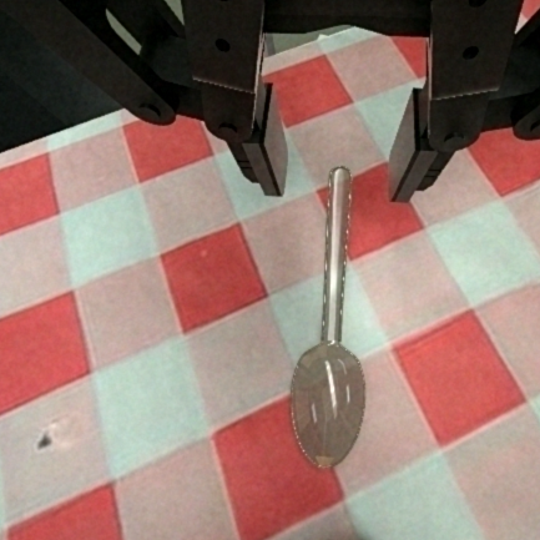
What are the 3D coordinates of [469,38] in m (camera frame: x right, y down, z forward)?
(0.031, -0.037, 0.042)

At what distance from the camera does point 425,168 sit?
87 mm

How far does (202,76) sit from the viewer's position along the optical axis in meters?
0.06

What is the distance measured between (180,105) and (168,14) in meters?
0.02

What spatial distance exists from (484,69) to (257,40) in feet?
0.13

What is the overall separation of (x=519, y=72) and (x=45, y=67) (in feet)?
1.26

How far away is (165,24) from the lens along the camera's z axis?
0.251 feet

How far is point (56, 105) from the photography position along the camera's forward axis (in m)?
0.31

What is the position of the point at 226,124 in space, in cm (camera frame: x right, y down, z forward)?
(-1.0, -3.9, 8.0)

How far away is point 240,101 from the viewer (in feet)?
0.24

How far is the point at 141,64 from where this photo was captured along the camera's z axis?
7.0cm

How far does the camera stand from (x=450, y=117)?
64 mm

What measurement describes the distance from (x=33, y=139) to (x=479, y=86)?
14.85 inches

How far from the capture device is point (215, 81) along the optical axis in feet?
0.20
